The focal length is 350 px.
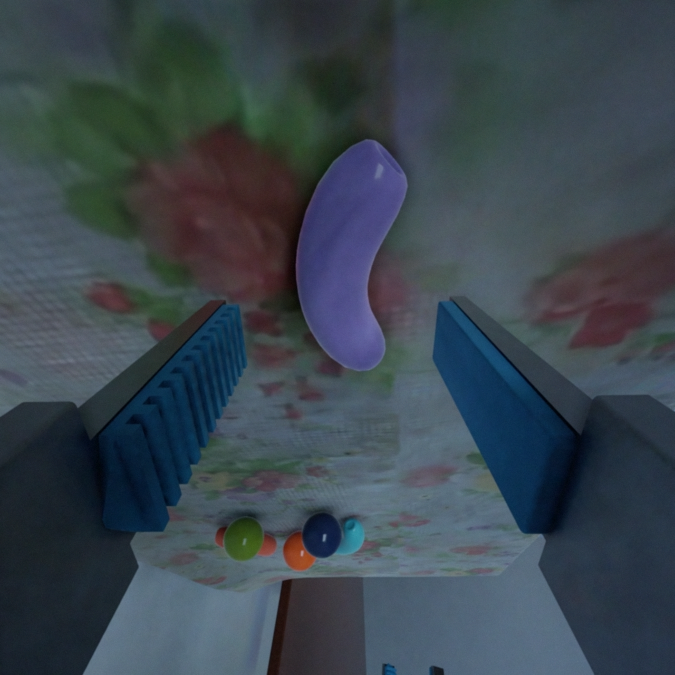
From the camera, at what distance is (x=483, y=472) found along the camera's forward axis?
8.94 inches

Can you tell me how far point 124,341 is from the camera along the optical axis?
0.129 m

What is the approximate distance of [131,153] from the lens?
8.0 centimetres

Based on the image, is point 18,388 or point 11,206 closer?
point 11,206

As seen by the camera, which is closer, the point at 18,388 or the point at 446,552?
the point at 18,388

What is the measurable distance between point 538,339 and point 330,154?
9.9cm

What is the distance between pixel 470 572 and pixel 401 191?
622mm

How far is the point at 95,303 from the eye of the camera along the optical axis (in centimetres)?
11.5

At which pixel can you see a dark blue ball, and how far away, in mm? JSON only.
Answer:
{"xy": [324, 530], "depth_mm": 270}

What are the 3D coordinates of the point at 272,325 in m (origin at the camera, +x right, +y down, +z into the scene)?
(-0.023, -0.004, 0.123)

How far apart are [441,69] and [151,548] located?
460mm

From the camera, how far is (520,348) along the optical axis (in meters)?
0.057

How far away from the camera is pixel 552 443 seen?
3.8 cm

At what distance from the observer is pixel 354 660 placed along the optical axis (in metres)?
1.334

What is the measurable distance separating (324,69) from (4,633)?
9.0 centimetres

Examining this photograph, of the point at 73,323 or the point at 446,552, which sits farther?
the point at 446,552

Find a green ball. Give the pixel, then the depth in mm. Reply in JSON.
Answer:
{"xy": [248, 537], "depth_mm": 281}

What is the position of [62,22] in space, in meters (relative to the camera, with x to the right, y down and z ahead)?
(-0.050, -0.058, 0.064)

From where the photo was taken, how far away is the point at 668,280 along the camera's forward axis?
0.108 metres
